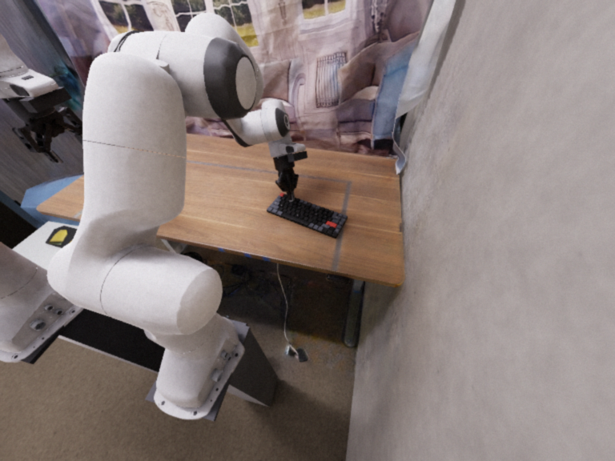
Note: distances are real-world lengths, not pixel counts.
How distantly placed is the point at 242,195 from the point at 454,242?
2.658ft

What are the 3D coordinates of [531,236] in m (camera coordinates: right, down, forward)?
(0.267, 0.007, 0.272)

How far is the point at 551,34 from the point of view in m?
0.307

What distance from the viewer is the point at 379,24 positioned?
80.8 cm

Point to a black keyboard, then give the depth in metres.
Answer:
(292, 211), 0.906 metres

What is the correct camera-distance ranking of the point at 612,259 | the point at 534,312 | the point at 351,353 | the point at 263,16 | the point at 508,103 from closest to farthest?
the point at 612,259
the point at 534,312
the point at 508,103
the point at 263,16
the point at 351,353

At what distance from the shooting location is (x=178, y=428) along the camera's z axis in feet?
3.768

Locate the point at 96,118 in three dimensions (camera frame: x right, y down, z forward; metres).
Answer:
(-0.230, -0.122, 0.248)

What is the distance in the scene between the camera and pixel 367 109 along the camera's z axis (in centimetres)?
106.3

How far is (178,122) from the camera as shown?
29.5 centimetres

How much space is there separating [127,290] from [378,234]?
0.746 meters

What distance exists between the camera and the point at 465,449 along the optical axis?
30.8cm

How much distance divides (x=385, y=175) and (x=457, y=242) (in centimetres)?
71.0

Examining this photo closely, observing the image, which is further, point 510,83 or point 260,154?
point 260,154

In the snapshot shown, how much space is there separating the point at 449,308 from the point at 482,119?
37.0cm

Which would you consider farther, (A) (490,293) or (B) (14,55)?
(B) (14,55)

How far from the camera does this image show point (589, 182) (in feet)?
0.712

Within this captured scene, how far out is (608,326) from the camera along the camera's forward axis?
0.180m
